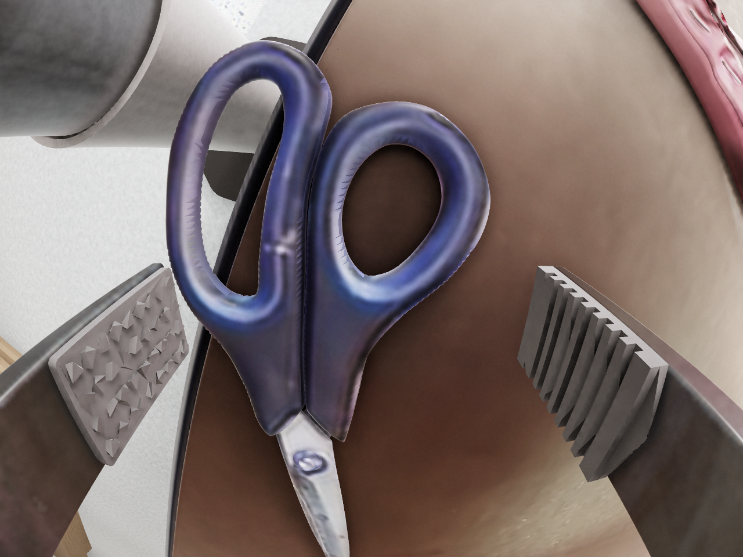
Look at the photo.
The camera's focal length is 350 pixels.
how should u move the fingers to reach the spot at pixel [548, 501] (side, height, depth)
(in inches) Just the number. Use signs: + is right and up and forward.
(3.6, -4.6, 0.6)

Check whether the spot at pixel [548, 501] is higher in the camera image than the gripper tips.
no

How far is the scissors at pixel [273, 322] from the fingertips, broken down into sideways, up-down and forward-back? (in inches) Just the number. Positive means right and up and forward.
(-0.8, -0.3, 0.4)

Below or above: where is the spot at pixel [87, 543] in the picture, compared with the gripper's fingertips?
below

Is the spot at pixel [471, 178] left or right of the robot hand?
right

